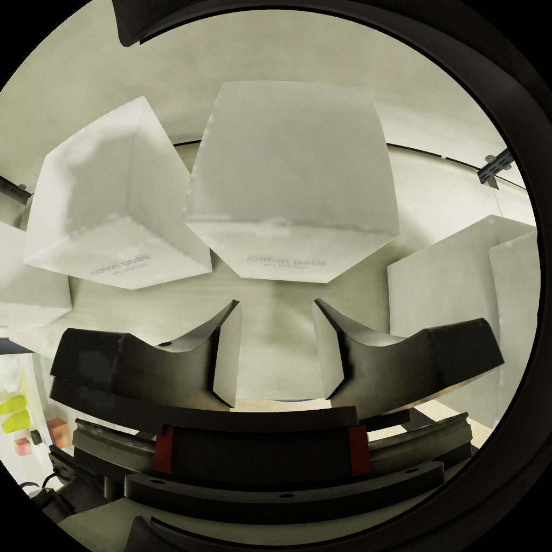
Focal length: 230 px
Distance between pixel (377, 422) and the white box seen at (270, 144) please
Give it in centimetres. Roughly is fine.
approximately 12 cm

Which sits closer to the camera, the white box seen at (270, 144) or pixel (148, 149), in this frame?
the white box seen at (270, 144)

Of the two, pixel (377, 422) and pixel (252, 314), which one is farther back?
pixel (252, 314)

